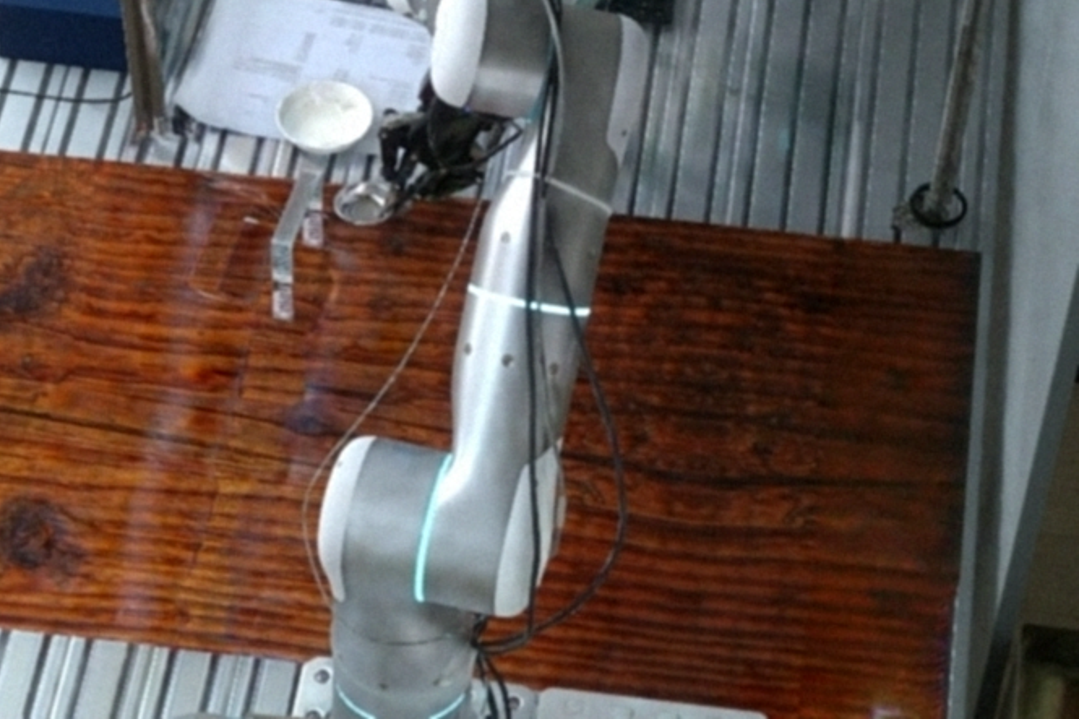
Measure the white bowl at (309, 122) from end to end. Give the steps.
Physical span: about 10.0 cm
Opposite edges: (276, 117), (371, 117)
Span in pixels = 371 - 276 = 95 px
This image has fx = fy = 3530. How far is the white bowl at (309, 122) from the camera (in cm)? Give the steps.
Depth = focal length * physical span / span in pixels = 3530 * 10.0 / 95 = 371.6 cm
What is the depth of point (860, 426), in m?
3.507
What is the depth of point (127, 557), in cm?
338.4
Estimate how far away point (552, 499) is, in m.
2.905
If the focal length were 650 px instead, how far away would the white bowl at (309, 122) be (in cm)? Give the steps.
Depth = focal length * physical span / span in pixels = 650 * 10.0 / 95 = 68.4 cm
